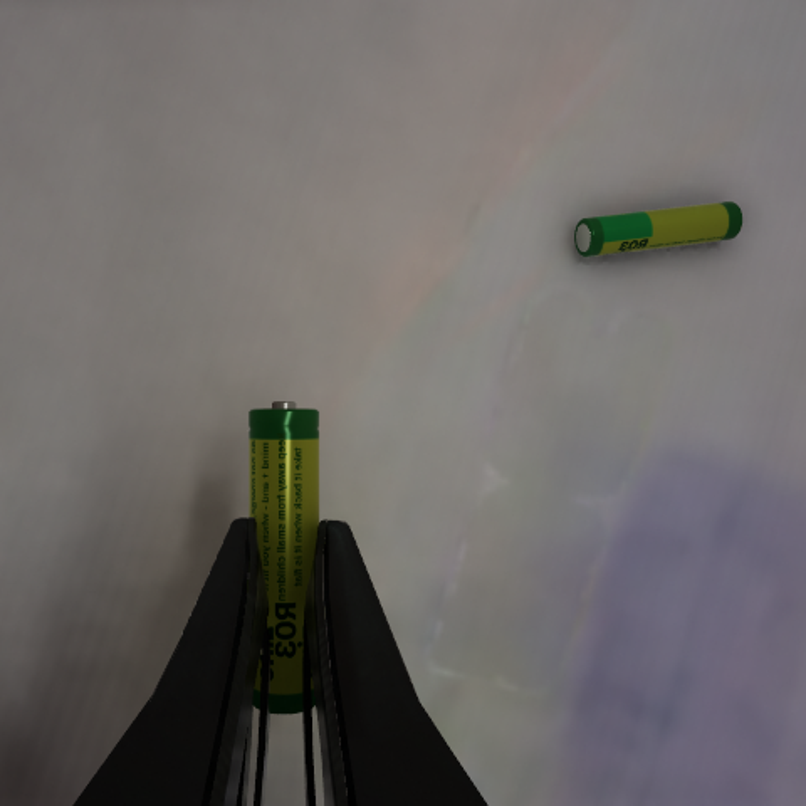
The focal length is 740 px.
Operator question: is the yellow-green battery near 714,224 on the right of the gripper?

yes

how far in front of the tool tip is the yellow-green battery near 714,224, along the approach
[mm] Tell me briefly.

That'd be 111 mm.

